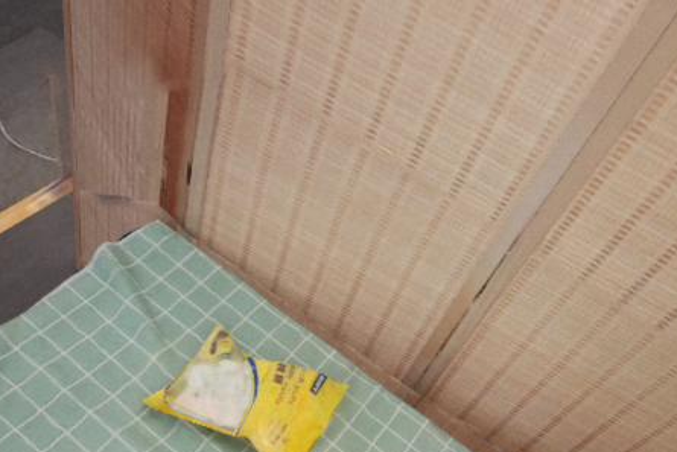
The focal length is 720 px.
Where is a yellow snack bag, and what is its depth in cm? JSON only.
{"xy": [230, 390], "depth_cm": 100.6}
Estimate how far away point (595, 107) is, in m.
0.801
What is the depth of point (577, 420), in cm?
121.5
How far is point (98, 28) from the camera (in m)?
1.236
